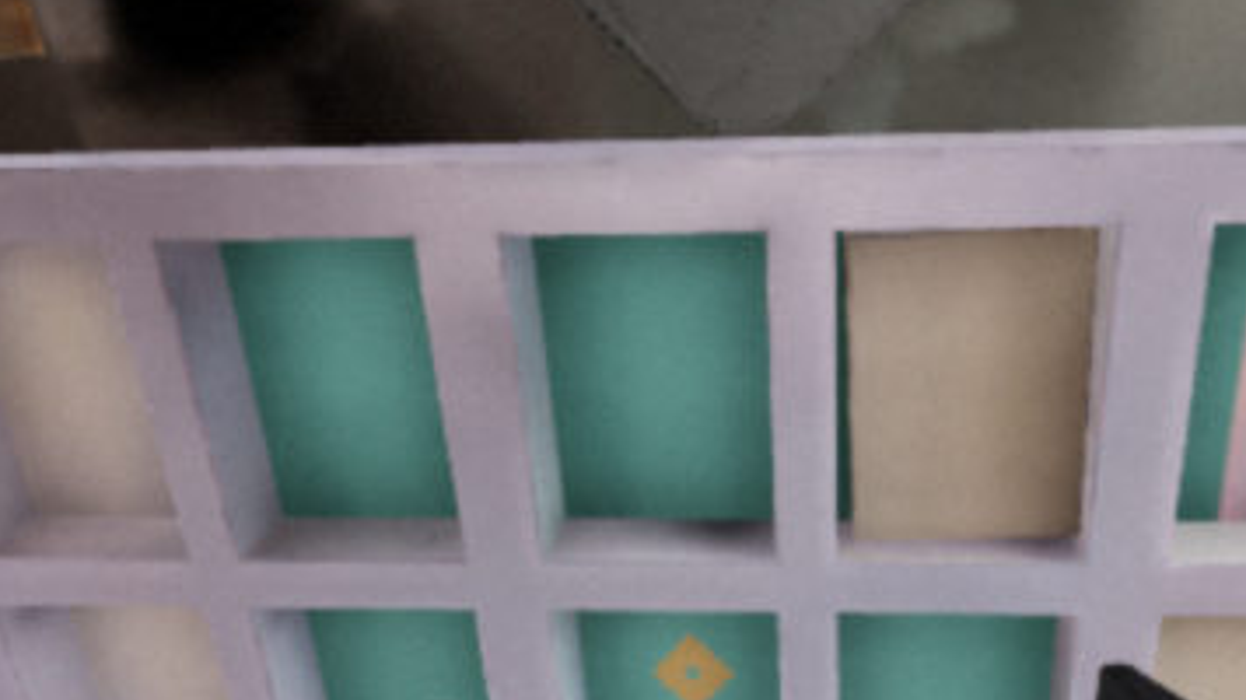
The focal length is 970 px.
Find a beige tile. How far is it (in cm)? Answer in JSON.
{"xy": [932, 306], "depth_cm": 14.8}
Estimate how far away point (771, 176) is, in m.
0.139
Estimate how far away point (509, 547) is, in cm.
16.4
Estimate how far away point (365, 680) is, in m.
0.194
